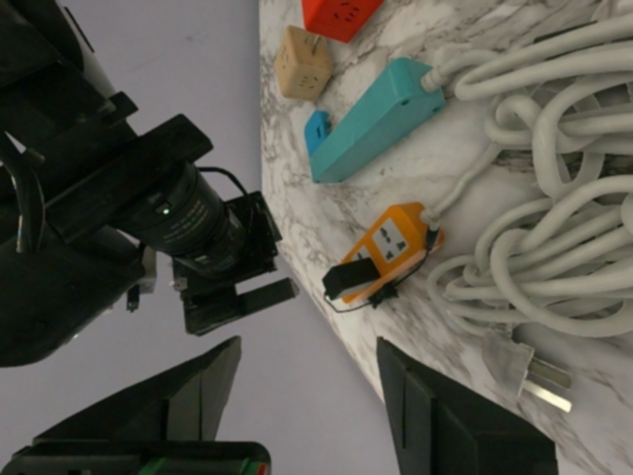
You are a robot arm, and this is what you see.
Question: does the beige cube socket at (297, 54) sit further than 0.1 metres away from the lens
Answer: yes

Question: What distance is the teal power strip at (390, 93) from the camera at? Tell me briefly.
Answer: Roughly 0.164 metres from the viewpoint.

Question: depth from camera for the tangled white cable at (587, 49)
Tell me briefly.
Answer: Roughly 0.088 metres from the viewpoint.

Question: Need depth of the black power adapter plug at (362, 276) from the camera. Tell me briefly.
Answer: Close to 0.221 metres.

